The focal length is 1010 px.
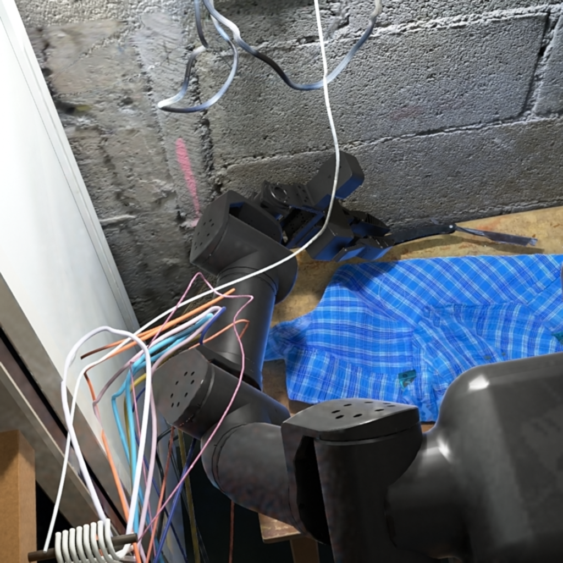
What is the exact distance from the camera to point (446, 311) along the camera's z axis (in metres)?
1.457

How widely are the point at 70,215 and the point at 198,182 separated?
7.83 inches

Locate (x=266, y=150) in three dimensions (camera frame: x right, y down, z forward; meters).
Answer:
(-0.020, -0.176, 1.355)

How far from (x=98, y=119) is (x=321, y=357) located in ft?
1.444

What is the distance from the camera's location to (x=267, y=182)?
1.325m

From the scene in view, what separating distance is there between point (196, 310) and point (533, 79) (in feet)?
1.763

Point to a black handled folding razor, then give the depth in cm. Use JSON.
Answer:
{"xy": [432, 230], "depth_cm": 150.2}

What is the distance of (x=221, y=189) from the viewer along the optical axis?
4.645 ft

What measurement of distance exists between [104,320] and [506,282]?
1.928ft

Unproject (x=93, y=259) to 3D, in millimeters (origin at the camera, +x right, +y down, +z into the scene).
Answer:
(-260, -31, 1393)

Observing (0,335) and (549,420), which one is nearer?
(549,420)

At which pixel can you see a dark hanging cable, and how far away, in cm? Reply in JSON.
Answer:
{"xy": [272, 65], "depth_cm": 111.6}

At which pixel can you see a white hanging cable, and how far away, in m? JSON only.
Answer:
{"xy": [326, 71], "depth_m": 1.009}

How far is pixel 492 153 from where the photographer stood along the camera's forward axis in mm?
1436

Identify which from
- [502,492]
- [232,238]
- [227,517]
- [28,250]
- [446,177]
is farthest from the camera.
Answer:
[227,517]

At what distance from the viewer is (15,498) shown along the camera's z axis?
825 mm

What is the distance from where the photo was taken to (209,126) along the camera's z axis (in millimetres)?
1299

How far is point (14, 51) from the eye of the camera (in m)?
1.083

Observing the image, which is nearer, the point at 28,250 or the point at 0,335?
the point at 28,250

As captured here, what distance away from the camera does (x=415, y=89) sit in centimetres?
129.1
